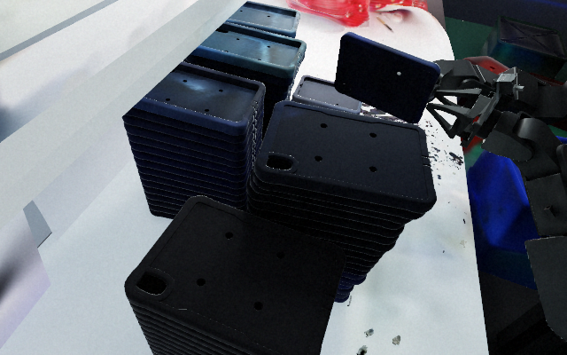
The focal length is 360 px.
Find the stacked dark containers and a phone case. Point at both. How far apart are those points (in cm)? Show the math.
Stacked dark containers: at (147, 162), depth ≈ 62.8 cm
Phone case: at (363, 78), depth ≈ 76.5 cm
Gap across the image ≈ 44.4 cm
Depth gap = 76.5 - 62.8 = 13.7 cm
Total distance = √(gap across the image² + depth gap²) = √(44.4² + 13.7²) = 46.5 cm
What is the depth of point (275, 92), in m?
0.67
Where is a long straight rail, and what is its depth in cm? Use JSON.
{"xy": [52, 145], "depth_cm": 24.6}
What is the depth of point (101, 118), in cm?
28.2
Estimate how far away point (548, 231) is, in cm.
63.3
